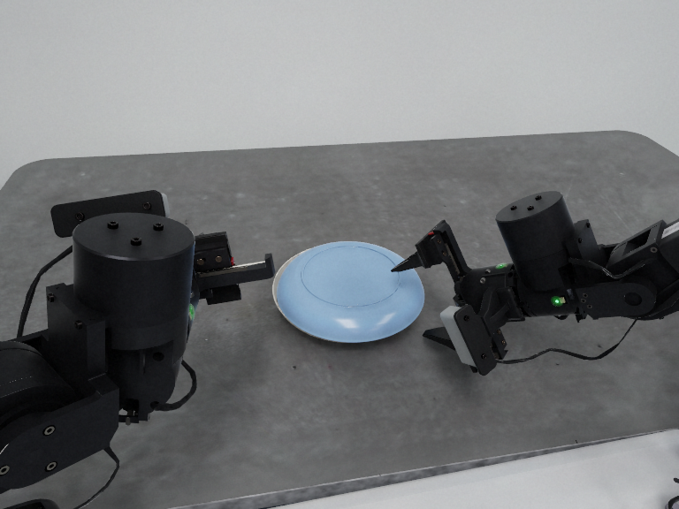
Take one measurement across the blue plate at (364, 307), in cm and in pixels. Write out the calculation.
Actual size ≈ 18.9 cm
Edges: (276, 292), (424, 292)
Size in pixels = 424 - 276 = 148 px
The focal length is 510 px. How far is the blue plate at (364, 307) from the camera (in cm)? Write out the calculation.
Depth = focal length * actual size / size in pixels = 510 * 18.9 / 148 = 65.1 cm
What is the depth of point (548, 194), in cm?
46.9
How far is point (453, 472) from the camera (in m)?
0.520
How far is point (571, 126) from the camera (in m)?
1.205
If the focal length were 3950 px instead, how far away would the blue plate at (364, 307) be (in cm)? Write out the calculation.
Depth = focal length * actual size / size in pixels = 3950 * 18.9 / 148 = 504.4 cm
